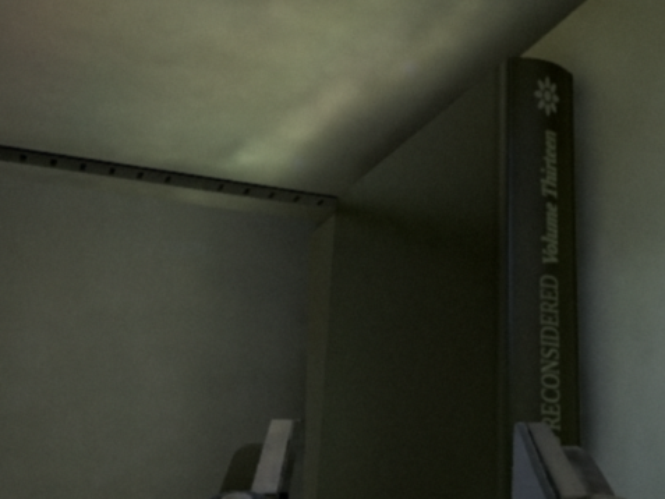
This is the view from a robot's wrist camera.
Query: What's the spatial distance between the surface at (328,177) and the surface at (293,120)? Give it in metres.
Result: I'd say 0.069m.
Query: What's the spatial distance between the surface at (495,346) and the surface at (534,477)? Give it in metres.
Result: I'd say 0.084m.
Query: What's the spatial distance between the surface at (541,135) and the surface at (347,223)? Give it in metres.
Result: I'd say 0.136m.
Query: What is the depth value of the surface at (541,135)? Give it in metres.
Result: It's about 0.244m away.
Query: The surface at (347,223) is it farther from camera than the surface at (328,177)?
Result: No
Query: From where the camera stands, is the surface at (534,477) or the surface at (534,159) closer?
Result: The surface at (534,477) is closer.
